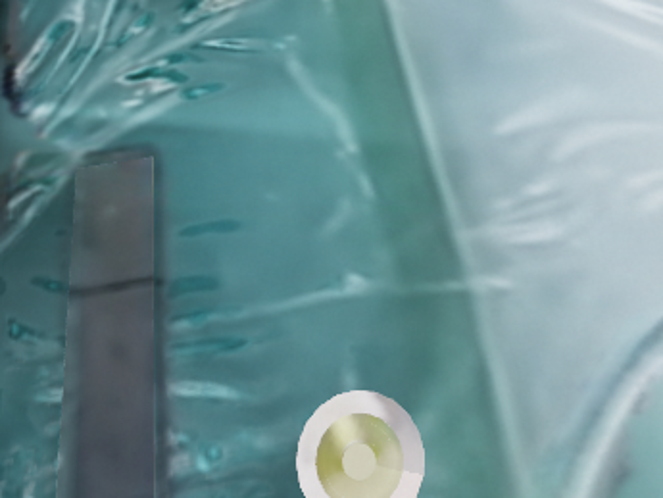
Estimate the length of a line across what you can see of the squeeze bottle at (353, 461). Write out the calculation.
Physical size ~ 3.2 cm
Edges: (296, 461), (424, 461)
Size in the image = 424 - 296 = 128 px
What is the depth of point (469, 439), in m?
0.219
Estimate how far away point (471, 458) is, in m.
0.216
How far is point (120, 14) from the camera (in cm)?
31.1
